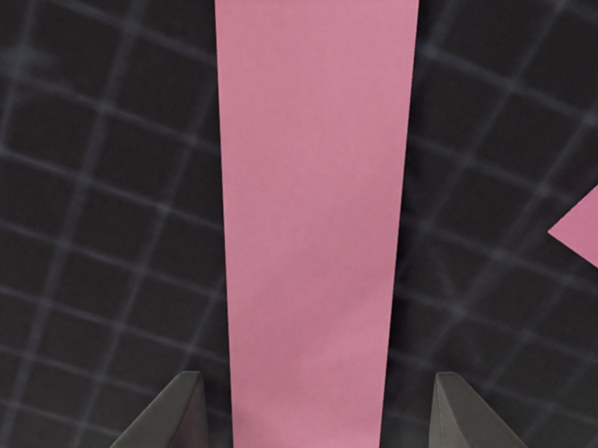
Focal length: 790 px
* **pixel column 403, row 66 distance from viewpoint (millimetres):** 83
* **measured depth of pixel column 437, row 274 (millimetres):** 100
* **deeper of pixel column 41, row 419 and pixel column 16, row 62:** pixel column 41, row 419
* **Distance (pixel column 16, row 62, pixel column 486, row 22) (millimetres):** 50
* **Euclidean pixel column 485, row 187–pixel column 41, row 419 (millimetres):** 71
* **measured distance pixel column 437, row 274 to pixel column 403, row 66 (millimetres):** 29
